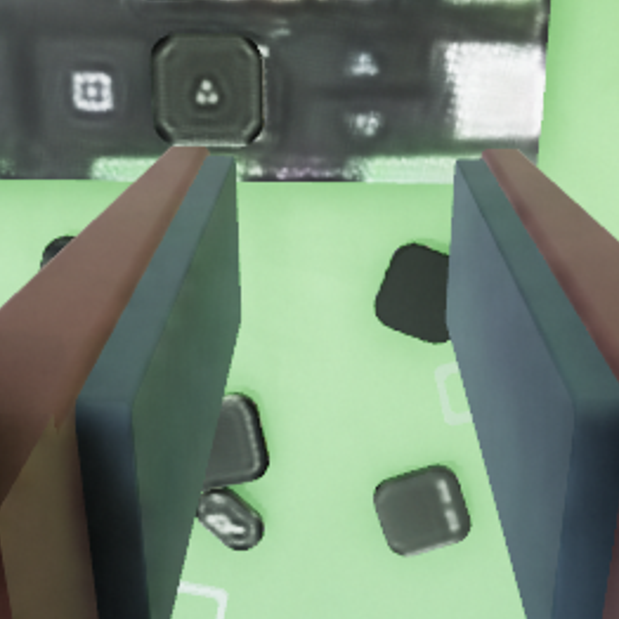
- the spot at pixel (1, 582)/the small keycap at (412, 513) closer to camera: spot at pixel (1, 582)
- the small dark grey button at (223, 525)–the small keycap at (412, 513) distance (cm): 3.4
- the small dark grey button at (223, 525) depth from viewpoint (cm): 17.3
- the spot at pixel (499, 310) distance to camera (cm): 7.6
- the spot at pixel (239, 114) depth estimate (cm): 15.2
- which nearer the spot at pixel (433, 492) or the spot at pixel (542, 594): spot at pixel (542, 594)
